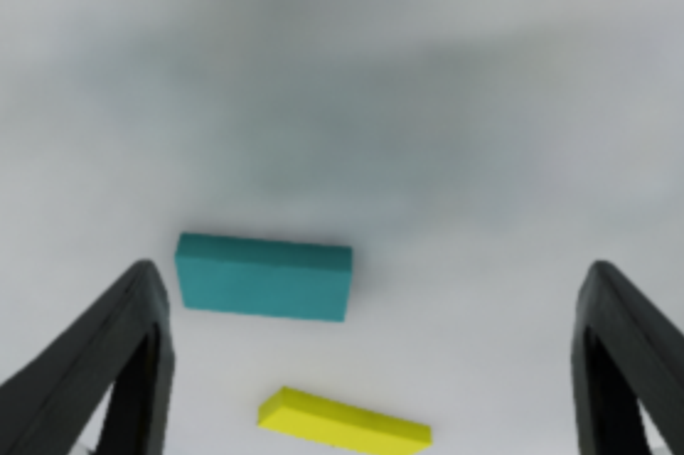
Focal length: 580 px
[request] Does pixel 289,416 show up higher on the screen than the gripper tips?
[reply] no
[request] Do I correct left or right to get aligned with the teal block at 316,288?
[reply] left
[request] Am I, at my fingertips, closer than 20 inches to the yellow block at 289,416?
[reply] yes
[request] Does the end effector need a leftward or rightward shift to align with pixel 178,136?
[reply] left
